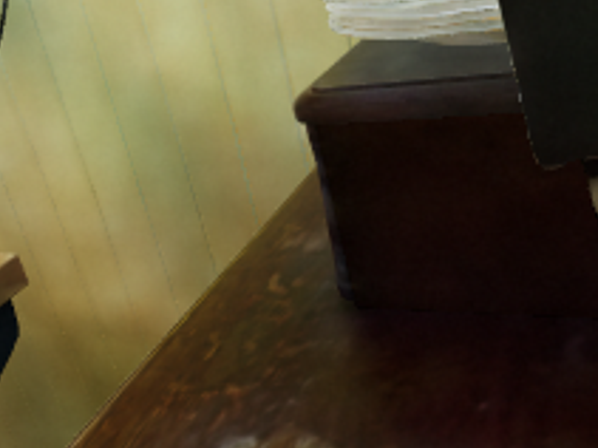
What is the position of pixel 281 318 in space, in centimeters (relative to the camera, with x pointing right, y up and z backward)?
(-0.9, -5.1, -40.1)

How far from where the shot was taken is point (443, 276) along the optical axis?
361 mm

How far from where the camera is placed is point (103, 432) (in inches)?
13.76

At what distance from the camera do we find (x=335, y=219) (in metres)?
0.373

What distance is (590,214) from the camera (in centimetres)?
31.5

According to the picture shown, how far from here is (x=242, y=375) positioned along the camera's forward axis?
1.194 feet

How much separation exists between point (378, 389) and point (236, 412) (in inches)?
2.58

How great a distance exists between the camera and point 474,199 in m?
0.333

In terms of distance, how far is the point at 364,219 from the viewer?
0.362 meters

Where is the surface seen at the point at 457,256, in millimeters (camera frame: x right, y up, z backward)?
(77, -16, -352)

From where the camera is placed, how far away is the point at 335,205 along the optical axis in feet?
1.196

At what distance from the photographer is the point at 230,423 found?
33.4 cm

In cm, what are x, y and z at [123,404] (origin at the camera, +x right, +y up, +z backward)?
(-8.5, -8.8, -36.5)
